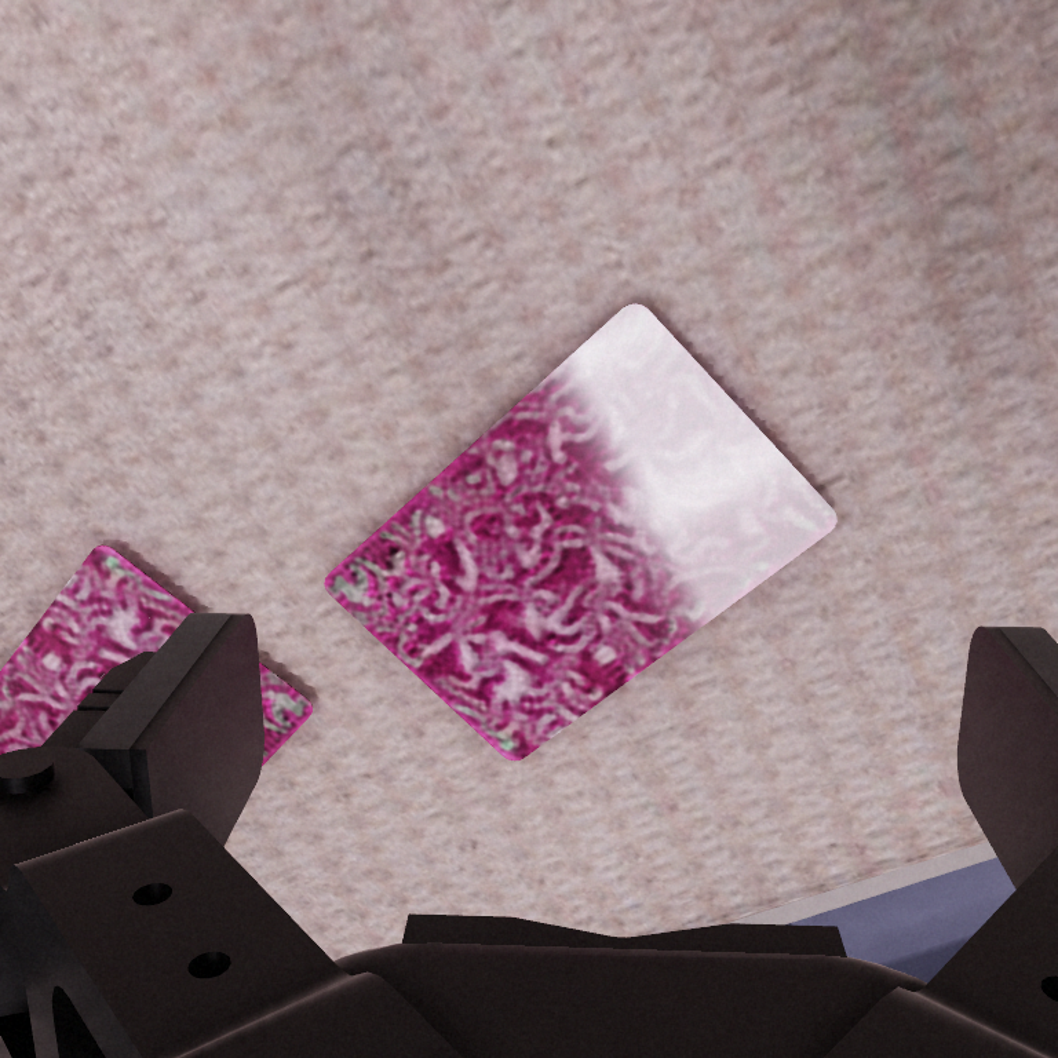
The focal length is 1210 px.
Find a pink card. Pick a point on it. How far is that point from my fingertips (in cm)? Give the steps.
Where the fingertips would meet: pixel (606, 672), depth ≈ 15.2 cm
Pink card: pixel (617, 434), depth ≈ 22.2 cm
Ahead = object depth − fingertip depth = 22.2 − 15.2 = 7.0 cm
Right of the fingertips ≈ 0.6 cm
Down from the fingertips ≈ -3.5 cm
Distance = √(ahead² + right² + down²) = √(7.0² + 0.6² + (-3.5)²) = 7.8 cm
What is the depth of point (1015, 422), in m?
0.214
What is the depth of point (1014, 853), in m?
0.127
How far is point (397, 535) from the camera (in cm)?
23.7
